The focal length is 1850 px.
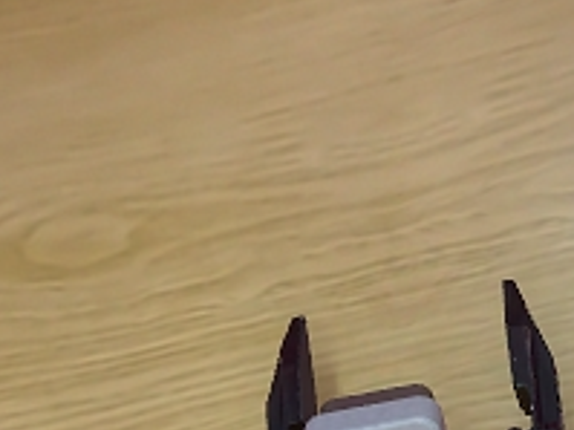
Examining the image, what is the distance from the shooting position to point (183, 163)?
892mm

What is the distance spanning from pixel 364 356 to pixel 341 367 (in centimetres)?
1.2

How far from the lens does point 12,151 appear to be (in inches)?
36.13

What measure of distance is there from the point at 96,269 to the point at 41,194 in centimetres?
4.9

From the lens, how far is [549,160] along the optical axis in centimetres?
84.5

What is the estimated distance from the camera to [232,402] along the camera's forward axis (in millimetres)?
861

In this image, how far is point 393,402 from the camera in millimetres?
637

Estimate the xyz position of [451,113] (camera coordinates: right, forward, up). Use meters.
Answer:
(0.076, 0.862, 0.047)

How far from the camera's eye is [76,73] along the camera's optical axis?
91.7cm

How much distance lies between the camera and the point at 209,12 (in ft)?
2.969

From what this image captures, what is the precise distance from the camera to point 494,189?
84.9 cm

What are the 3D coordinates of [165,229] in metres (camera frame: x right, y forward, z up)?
(-0.058, 0.888, -0.007)

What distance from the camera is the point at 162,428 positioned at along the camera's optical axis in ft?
2.845

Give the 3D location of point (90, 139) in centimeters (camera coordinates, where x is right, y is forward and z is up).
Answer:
(-9.6, 90.8, 3.6)
